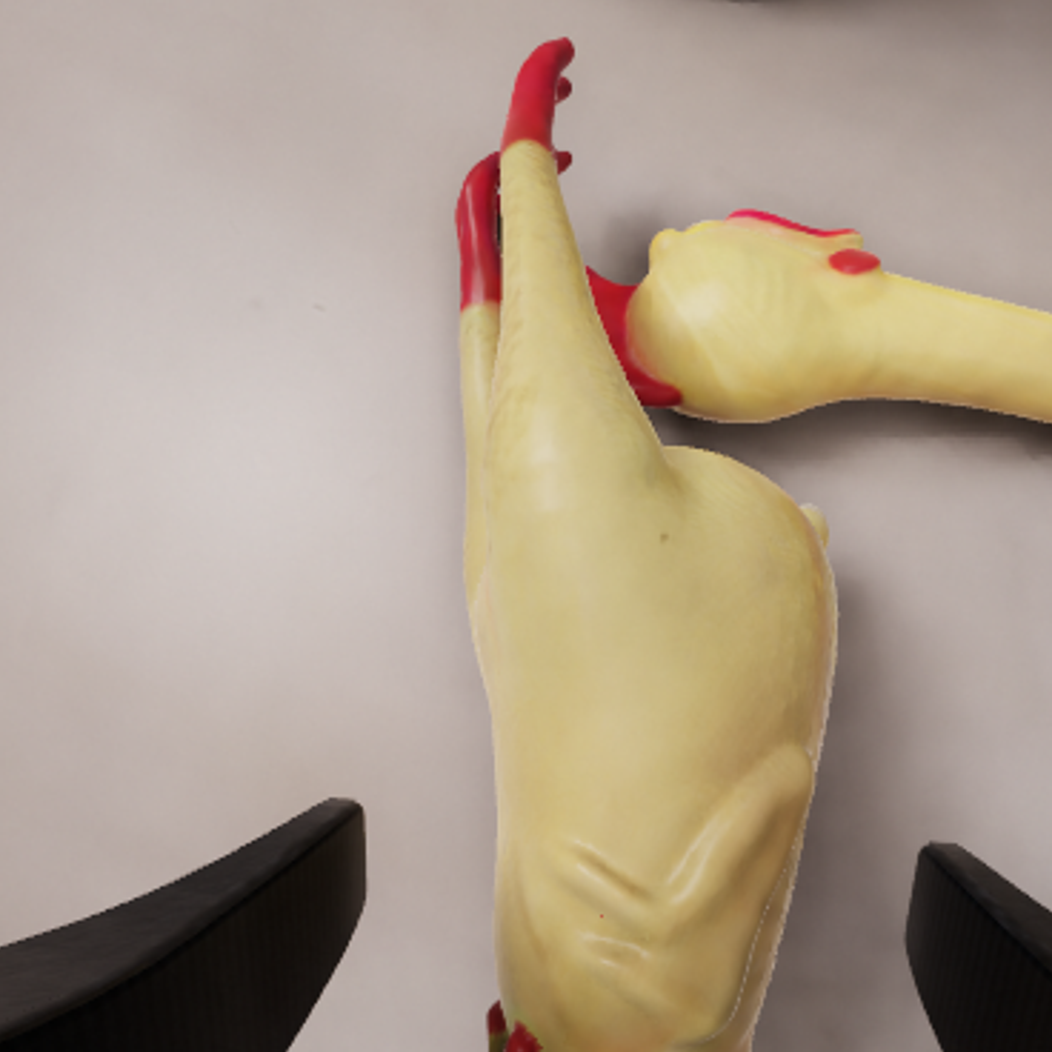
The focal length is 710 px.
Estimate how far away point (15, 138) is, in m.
0.207
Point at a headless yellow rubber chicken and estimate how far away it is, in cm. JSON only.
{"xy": [676, 881], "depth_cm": 10.6}
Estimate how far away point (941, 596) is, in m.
0.182
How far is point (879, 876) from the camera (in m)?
0.174
